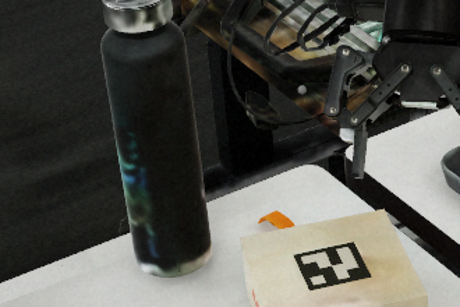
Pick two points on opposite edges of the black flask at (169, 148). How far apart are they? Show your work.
Real size ≈ 7.0 cm
Edge pixels: (118, 156), (199, 145)
Apparent size = √((199 − 118)² + (156 − 145)²) = 82 px
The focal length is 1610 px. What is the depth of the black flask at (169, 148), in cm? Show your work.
Distance = focal length × real size / apparent size = 1610 × 7.0 / 82 = 137.4 cm
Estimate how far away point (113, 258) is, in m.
1.483
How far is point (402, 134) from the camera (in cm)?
161.7
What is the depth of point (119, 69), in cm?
133.3
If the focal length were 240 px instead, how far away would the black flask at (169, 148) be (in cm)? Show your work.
Distance = focal length × real size / apparent size = 240 × 7.0 / 82 = 20.5 cm
